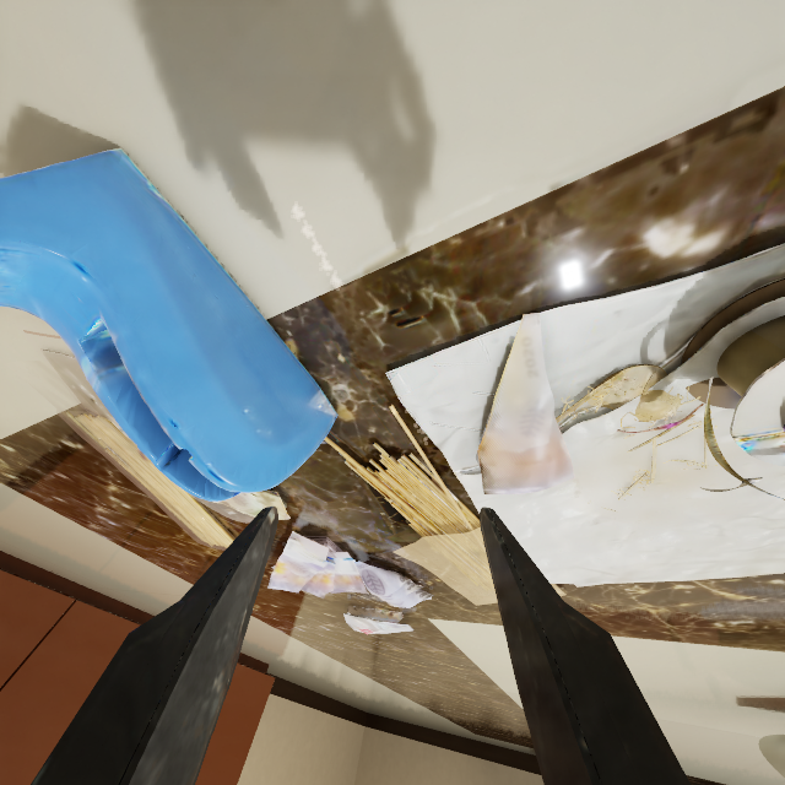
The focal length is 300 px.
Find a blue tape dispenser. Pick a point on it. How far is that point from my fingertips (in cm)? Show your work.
Where the fingertips would meet: pixel (378, 507), depth ≈ 8.9 cm
Blue tape dispenser: pixel (70, 218), depth ≈ 13.1 cm
Ahead = object depth - fingertip depth = 13.1 - 8.9 = 4.2 cm
Right of the fingertips ≈ -13.5 cm
Down from the fingertips ≈ -10.8 cm
Straight-line distance = sqrt(ahead^2 + right^2 + down^2) = sqrt(4.2^2 + (-13.5)^2 + (-10.8)^2) = 17.8 cm
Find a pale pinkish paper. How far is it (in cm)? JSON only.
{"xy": [519, 405], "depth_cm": 18.0}
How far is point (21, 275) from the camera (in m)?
0.132
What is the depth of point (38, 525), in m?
0.681
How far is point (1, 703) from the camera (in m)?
0.898
